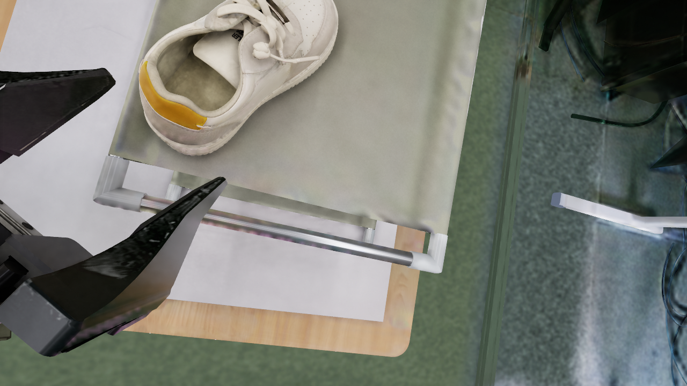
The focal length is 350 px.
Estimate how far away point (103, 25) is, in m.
0.416
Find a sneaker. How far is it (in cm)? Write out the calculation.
Pixel: (192, 75)
Edge pixels: (203, 16), (270, 99)
Apparent span = √((270 - 203)² + (99 - 16)²) = 107 px
Real span ≈ 6.7 cm
Distance = focal length × real span / apparent span = 350 × 6.7 / 107 = 21.9 cm
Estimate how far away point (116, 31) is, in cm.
42.0
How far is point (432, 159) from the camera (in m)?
0.301
